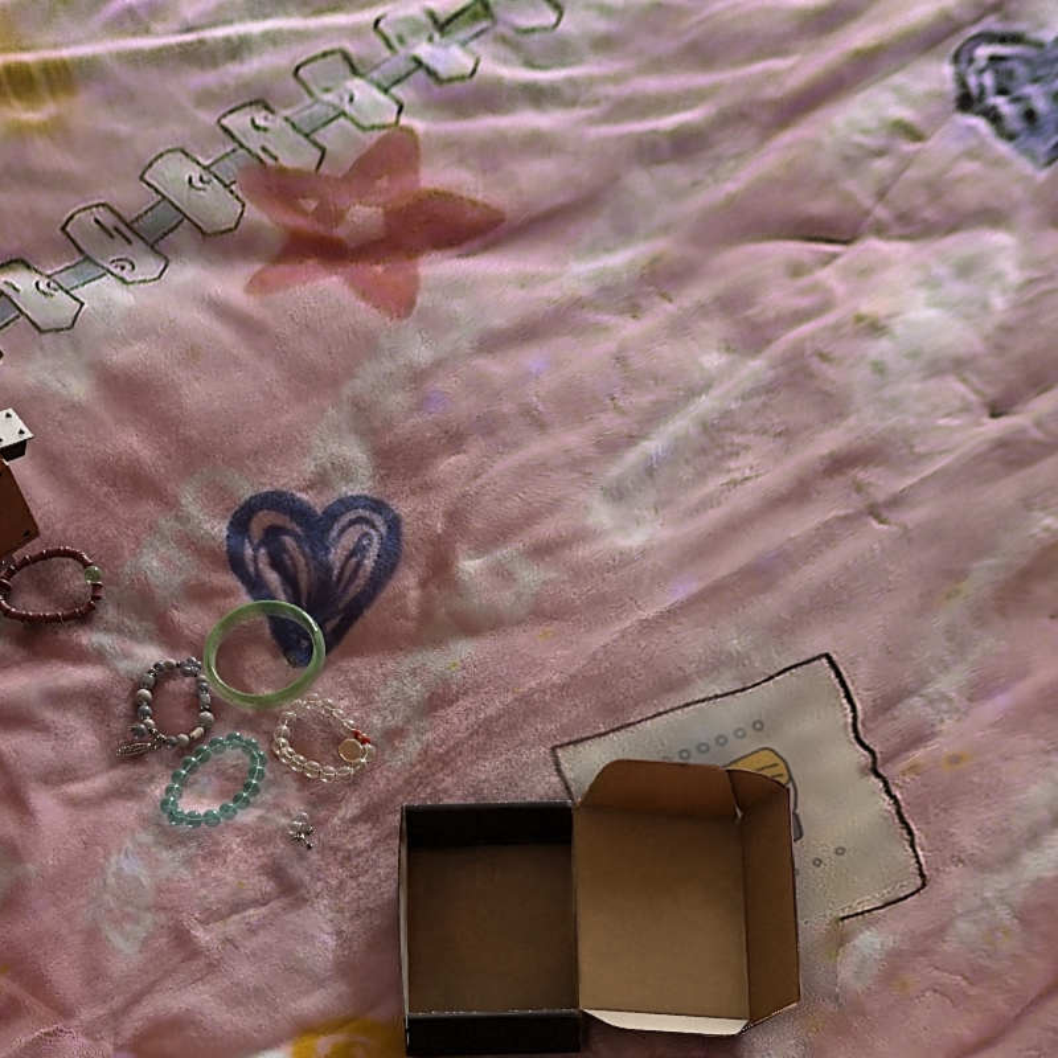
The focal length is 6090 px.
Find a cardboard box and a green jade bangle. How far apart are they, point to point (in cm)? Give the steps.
Cardboard box: pixel (709, 935), depth ≈ 358.7 cm
Green jade bangle: pixel (209, 652), depth ≈ 379.6 cm
Difference across the image ≈ 33.6 cm
Depth difference = 379.6 - 358.7 = 20.9 cm
Total distance = sqrt(difference across the image^2 + depth difference^2) = sqrt(33.6^2 + 20.9^2) = 39.6 cm
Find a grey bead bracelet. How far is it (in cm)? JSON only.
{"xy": [189, 671], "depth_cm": 380.1}
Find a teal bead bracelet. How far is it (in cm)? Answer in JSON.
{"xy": [250, 751], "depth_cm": 375.6}
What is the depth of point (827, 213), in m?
3.910
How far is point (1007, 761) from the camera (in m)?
3.623
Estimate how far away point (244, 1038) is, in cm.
362.6
